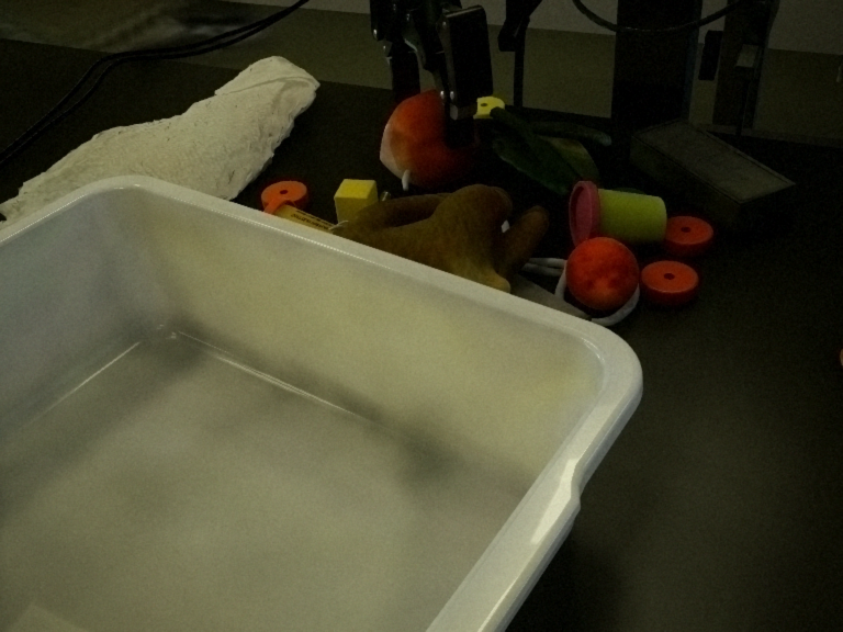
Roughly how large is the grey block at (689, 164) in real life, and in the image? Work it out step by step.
True span ≈ 13.2 cm
Endpoints: (633, 132), (782, 219)
Span in pixels = √((782 − 633)² + (219 − 132)²) = 173 px
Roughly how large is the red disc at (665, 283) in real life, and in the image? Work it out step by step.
True span ≈ 3.5 cm
Endpoints: (640, 283), (697, 283)
Span in pixels = 697 − 640 = 57 px
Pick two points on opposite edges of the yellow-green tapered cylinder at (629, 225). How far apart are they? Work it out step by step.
True span ≈ 3.5 cm
Endpoints: (627, 244), (633, 193)
Span in pixels = √((633 − 627)² + (244 − 193)²) = 51 px
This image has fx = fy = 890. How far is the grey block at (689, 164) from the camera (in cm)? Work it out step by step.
Depth = focal length × true span / span in pixels = 890 × 13.2 / 173 = 67.9 cm
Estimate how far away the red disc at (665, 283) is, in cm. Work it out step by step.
Depth = focal length × true span / span in pixels = 890 × 3.5 / 57 = 54.6 cm
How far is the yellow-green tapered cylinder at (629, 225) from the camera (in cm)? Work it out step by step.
Depth = focal length × true span / span in pixels = 890 × 3.5 / 51 = 61.1 cm
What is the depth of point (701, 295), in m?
0.569
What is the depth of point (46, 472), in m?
0.489
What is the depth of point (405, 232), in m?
0.539
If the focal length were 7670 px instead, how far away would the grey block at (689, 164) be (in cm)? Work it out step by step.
Depth = focal length × true span / span in pixels = 7670 × 13.2 / 173 = 585.2 cm
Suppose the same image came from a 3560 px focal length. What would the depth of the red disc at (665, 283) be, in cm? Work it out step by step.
Depth = focal length × true span / span in pixels = 3560 × 3.5 / 57 = 218.6 cm
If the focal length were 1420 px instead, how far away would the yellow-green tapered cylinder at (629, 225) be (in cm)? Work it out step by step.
Depth = focal length × true span / span in pixels = 1420 × 3.5 / 51 = 97.5 cm
